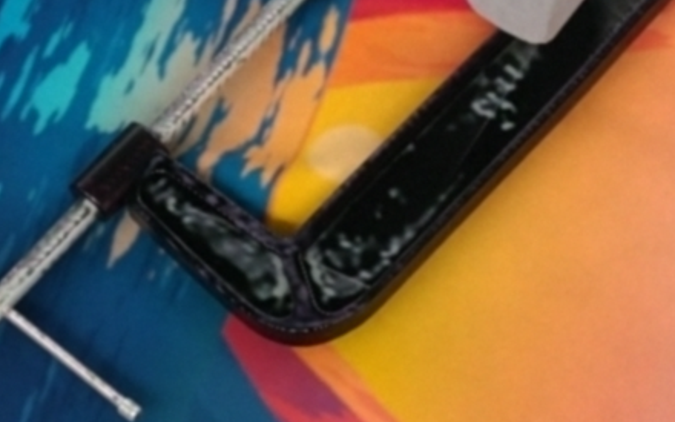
If I'm looking through this camera, how far away is the point at [356, 387]? Answer in a sentence.
Answer: Along the camera's viewing axis, the point at [356, 387] is 1.098 m out.
If I'm looking through this camera, how far away is the point at [309, 34]? Answer in a sentence.
Answer: Along the camera's viewing axis, the point at [309, 34] is 1.173 m out.
If I'm looking through this camera, how far away is the point at [42, 26]? Answer in a sentence.
Answer: Along the camera's viewing axis, the point at [42, 26] is 1.192 m out.
